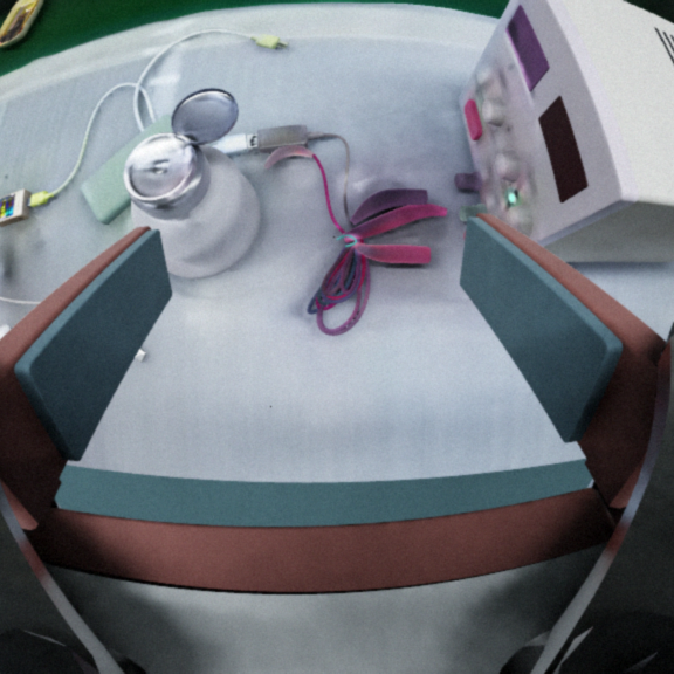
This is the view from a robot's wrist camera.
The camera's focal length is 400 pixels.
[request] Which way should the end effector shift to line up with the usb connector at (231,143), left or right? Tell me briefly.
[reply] Left.
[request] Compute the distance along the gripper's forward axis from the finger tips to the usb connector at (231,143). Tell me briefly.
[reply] 8 in from the fingertips.
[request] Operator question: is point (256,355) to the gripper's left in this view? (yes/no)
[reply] Yes.
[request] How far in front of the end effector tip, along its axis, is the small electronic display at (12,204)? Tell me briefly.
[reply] 7 in forward.
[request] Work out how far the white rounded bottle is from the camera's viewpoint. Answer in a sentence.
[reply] I'd estimate 7 in.
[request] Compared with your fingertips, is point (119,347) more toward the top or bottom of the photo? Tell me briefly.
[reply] Point (119,347) is nearer the bottom of the photo than the fingertips.
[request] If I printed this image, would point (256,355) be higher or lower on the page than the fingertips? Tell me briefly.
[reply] Point (256,355) is lower in the image.
